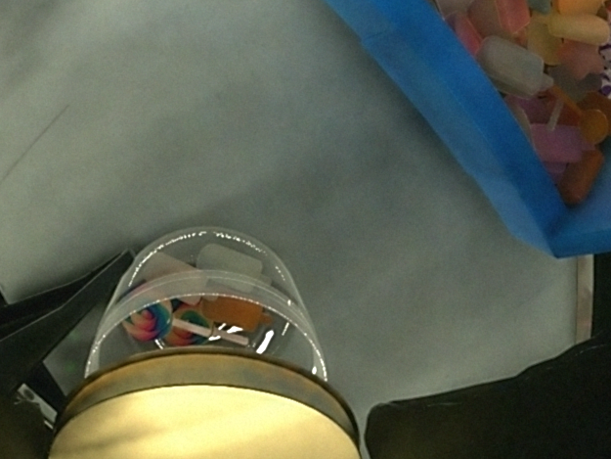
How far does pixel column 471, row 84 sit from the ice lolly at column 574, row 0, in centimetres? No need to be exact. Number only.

7

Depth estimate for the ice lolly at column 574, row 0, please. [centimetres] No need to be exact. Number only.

13

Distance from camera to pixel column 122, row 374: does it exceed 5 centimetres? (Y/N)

Y

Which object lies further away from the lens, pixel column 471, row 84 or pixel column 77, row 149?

pixel column 77, row 149

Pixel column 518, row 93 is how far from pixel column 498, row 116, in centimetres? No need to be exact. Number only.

2

